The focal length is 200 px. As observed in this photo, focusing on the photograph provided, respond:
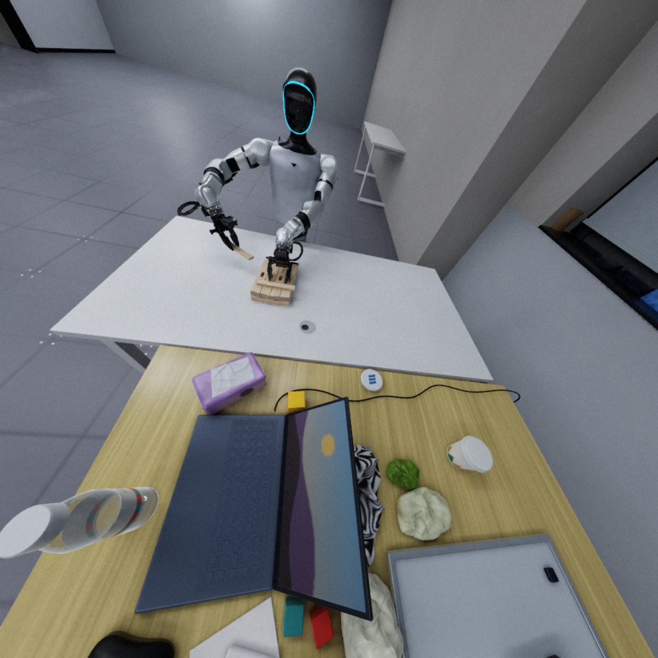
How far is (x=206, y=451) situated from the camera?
0.43 m

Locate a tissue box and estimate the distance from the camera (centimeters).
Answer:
[204,389], 46.0 centimeters

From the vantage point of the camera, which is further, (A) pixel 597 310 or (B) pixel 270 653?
(A) pixel 597 310

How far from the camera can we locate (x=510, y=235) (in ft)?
5.29

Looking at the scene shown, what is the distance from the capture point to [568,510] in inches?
20.65

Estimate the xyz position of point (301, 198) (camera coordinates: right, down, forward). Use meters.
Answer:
(-0.120, -0.576, 0.866)

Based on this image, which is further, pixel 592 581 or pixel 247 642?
pixel 592 581

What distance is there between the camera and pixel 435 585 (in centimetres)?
38.2

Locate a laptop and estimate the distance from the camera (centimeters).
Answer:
[257,505], 39.4 centimeters

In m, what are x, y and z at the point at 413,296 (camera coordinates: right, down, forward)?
(0.413, -0.158, 0.960)

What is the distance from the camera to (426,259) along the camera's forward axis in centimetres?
212.0

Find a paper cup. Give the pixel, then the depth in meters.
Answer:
[472,447], 0.489 meters

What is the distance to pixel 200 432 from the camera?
447 millimetres

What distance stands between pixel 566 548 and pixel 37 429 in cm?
203.0

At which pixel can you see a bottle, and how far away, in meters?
[34,524], 0.202 meters

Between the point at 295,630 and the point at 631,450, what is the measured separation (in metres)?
1.57

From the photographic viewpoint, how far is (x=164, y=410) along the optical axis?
47.2 centimetres

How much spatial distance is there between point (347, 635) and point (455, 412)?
539 millimetres

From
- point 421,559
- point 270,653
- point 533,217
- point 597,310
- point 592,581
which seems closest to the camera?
point 270,653

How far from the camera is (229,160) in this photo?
30.19 inches

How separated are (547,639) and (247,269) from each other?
1.22 m
